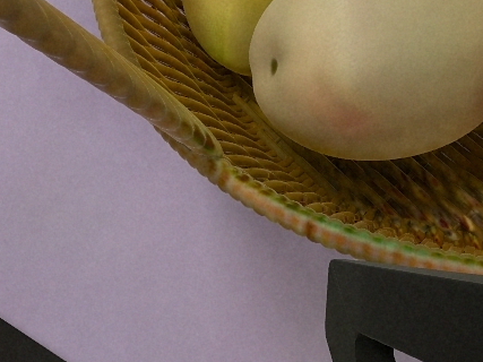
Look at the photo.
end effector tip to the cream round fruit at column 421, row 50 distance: 98 millimetres
